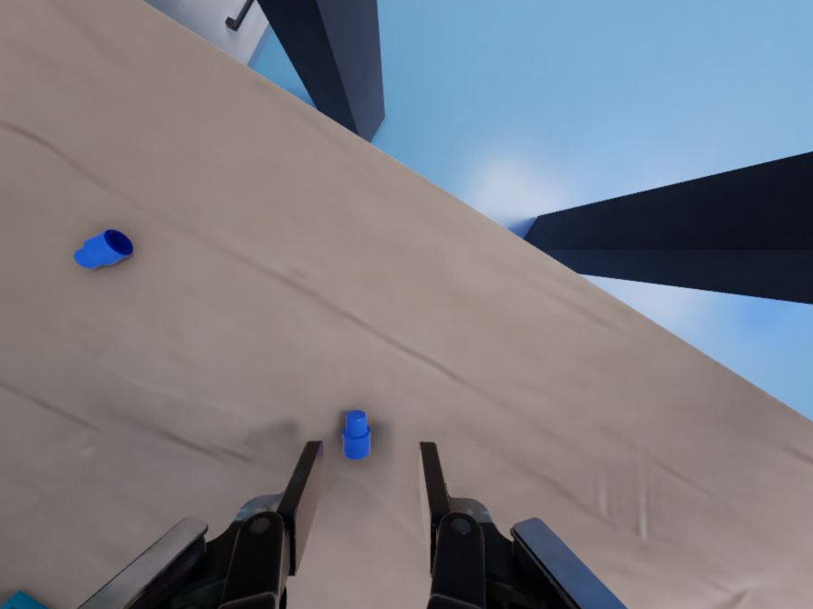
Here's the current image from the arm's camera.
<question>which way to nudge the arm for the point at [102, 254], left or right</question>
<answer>Left</answer>
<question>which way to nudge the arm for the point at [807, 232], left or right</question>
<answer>Right</answer>
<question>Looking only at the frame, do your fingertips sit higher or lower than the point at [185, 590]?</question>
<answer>Higher</answer>
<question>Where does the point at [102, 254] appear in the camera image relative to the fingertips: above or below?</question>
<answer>Above</answer>
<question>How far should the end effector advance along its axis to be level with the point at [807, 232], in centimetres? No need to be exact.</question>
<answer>15 cm</answer>
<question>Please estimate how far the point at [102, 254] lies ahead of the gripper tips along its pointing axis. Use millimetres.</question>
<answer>15 mm</answer>
